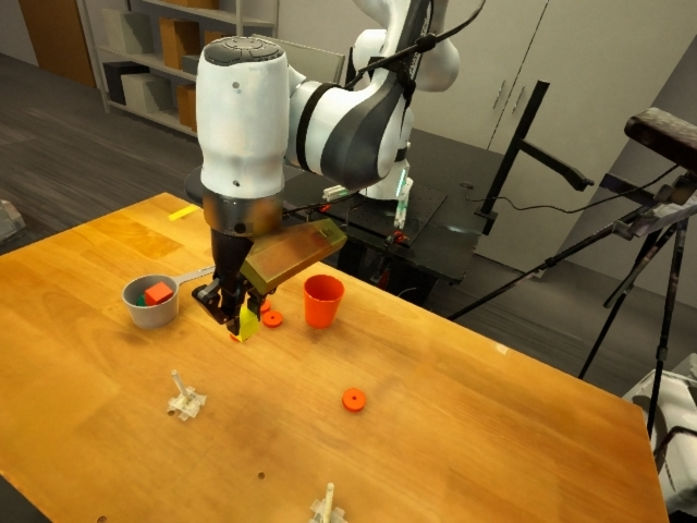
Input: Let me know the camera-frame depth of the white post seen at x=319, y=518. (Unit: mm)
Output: 429 mm
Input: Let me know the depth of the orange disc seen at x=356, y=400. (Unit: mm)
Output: 557 mm
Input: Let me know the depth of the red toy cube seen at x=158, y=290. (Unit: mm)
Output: 588 mm
